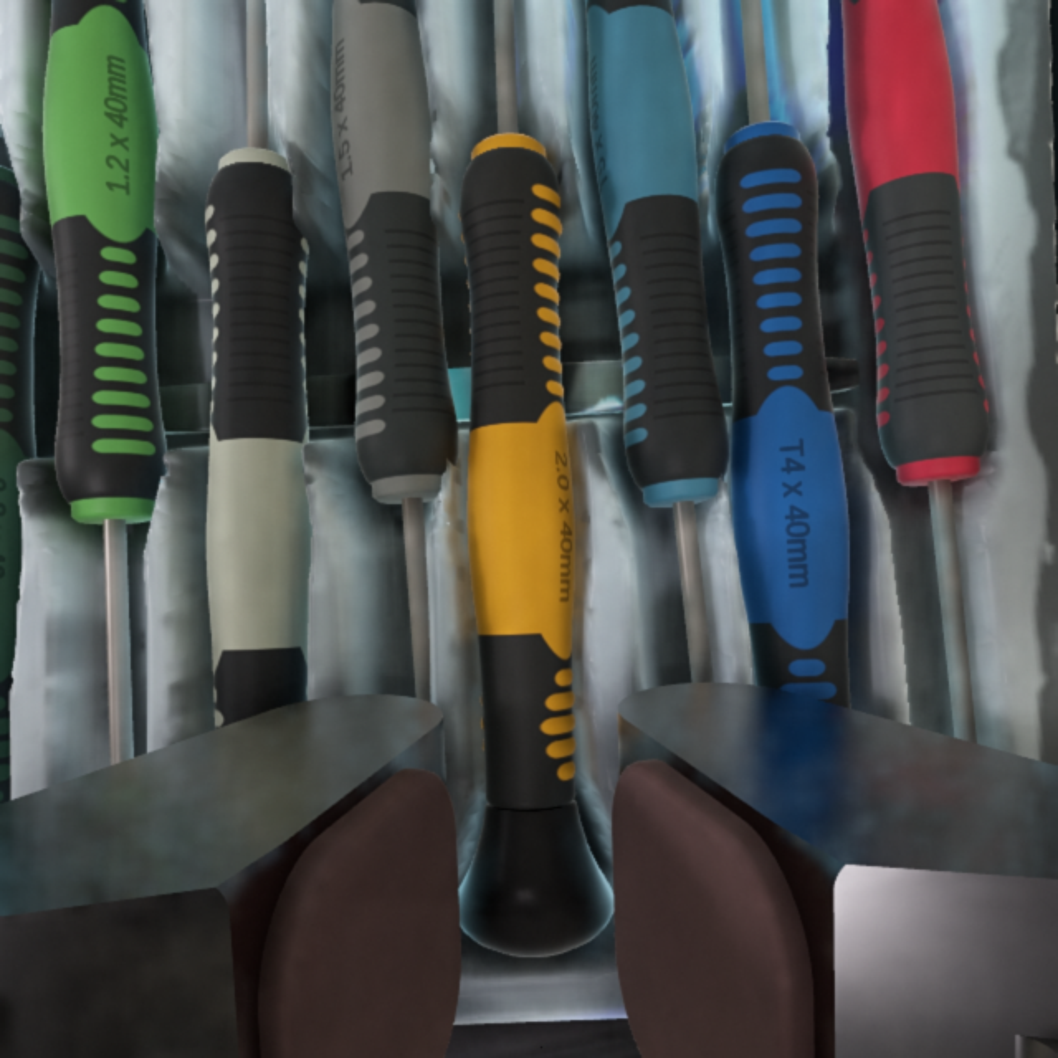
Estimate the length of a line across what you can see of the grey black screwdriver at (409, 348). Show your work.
Physical size ≈ 1.1 cm
Opposite edges: (357, 353), (444, 346)
Size in the image = √((444 - 357)² + (353 - 346)²) = 87 px
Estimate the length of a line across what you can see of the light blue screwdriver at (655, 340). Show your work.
Physical size ≈ 1.1 cm
Opposite edges: (621, 344), (708, 334)
Size in the image = √((708 - 621)² + (344 - 334)²) = 88 px
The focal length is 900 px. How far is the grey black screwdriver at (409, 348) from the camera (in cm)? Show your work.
Depth = focal length × physical size / size in the image = 900 × 1.1 / 87 = 11.4 cm
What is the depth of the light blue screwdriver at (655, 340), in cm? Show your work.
Depth = focal length × physical size / size in the image = 900 × 1.1 / 88 = 11.3 cm
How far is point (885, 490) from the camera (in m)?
0.12
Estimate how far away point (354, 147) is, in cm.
11.3
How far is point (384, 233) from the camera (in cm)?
11.1
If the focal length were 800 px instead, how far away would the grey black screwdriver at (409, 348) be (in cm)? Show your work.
Depth = focal length × physical size / size in the image = 800 × 1.1 / 87 = 10.1 cm
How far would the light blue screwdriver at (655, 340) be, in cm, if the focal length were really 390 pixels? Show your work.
Depth = focal length × physical size / size in the image = 390 × 1.1 / 88 = 4.9 cm
